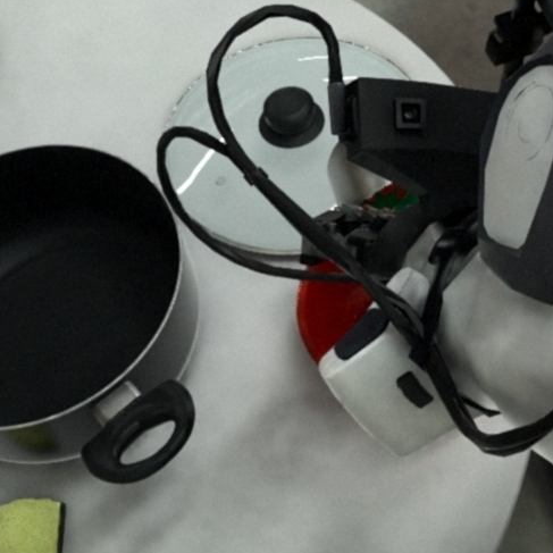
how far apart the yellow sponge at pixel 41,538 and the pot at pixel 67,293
Best guess: 214 millimeters.
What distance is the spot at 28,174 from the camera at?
Depth: 756 millimeters.
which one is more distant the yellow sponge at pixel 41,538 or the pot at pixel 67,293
the pot
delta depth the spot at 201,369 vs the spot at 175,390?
The spot at 201,369 sits 121 millimeters further back.
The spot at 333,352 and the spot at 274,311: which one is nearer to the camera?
It looks like the spot at 333,352 is nearer.
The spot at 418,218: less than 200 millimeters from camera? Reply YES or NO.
NO.
